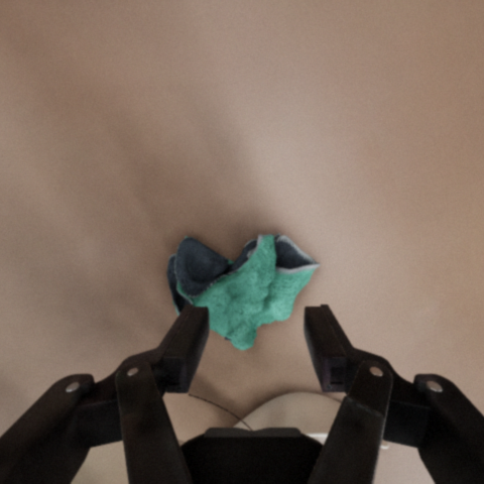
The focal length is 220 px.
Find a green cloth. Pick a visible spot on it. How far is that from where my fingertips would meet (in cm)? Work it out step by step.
Where the fingertips would meet: pixel (256, 312), depth: about 15.3 cm
Green cloth: pixel (263, 273), depth: about 21.2 cm
Forward = object depth - fingertip depth = 21.2 - 15.3 = 5.9 cm
Right of the fingertips: about 0.6 cm
Down from the fingertips: about -1.8 cm
Straight-line distance = sqrt(forward^2 + right^2 + down^2) = sqrt(5.9^2 + 0.6^2 + (-1.8)^2) = 6.2 cm
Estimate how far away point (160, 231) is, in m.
0.231
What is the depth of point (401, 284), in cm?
24.5
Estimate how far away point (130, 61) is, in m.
0.195
